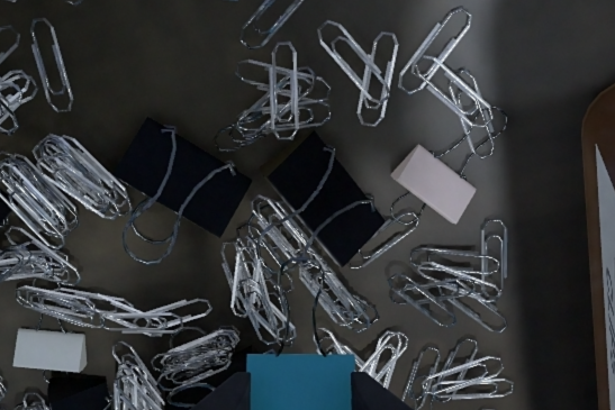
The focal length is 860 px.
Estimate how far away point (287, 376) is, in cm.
15.7
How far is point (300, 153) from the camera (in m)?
0.22
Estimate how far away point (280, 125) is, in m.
0.22
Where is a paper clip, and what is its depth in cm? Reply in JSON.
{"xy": [503, 252], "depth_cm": 23.3}
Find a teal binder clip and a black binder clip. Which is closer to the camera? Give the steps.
Teal binder clip: at (274, 375), depth ≈ 15.7 cm
Black binder clip: at (202, 178), depth ≈ 22.4 cm
Depths: 15.7 < 22.4
Closer: teal binder clip
